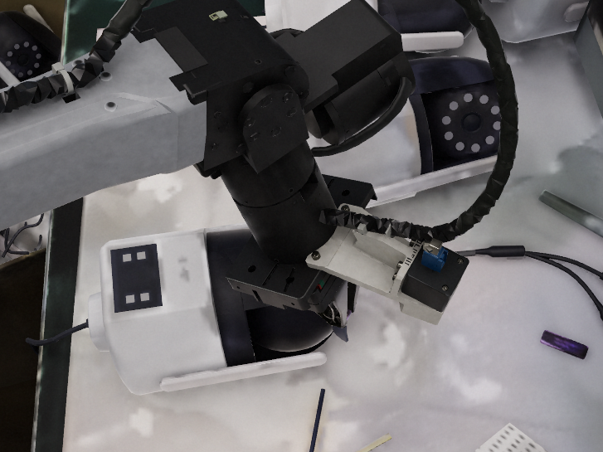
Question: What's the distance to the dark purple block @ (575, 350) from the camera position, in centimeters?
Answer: ~77.9 centimetres.

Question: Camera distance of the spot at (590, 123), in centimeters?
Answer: ~90.5 centimetres.

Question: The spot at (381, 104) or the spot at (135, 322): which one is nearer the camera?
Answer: The spot at (381, 104).

